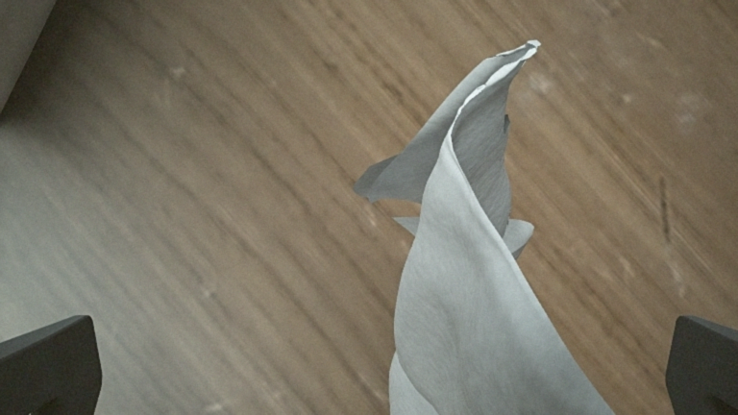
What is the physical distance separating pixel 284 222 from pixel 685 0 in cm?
16.1

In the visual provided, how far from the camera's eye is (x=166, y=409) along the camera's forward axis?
19.7 cm

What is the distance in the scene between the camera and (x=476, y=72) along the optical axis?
106 mm

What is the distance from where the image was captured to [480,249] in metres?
0.085

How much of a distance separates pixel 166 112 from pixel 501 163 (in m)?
0.120

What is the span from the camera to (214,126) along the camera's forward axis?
8.48 inches

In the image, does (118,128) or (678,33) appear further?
(678,33)

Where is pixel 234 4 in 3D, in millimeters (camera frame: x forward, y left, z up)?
(225, 39, 60)

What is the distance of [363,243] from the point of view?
219 millimetres

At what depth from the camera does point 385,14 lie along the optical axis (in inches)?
9.28

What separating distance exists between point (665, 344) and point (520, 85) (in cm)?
9.2

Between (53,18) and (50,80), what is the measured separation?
18 millimetres

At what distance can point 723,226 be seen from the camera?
0.249 metres

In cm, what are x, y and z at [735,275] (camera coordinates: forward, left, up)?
(24.6, -11.8, -2.2)

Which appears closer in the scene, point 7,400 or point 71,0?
point 7,400

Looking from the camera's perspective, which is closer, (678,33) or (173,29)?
(173,29)

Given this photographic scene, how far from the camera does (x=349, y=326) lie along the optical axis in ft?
0.698
